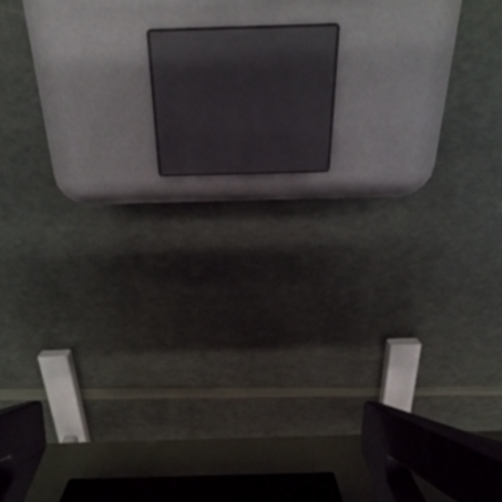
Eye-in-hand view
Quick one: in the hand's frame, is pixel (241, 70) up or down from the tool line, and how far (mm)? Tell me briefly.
182 mm up.
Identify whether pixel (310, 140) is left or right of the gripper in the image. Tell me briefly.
Right, judging by the image.
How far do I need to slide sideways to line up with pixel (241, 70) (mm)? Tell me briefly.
Looks like 25 mm right.
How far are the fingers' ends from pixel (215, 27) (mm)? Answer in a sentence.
That's about 408 mm.
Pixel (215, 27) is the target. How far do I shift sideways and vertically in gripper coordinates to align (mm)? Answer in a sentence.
Move 2 mm left and 222 mm up.
